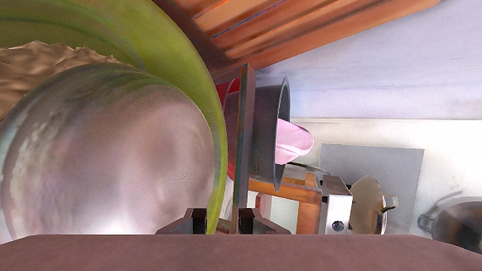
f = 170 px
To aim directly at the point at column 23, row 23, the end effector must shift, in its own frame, up.
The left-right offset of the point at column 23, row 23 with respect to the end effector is 14.1 cm left.
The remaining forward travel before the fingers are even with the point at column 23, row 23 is 0.5 cm.
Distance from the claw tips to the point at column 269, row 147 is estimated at 36.0 cm.
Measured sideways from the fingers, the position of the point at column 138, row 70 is 9.3 cm left.
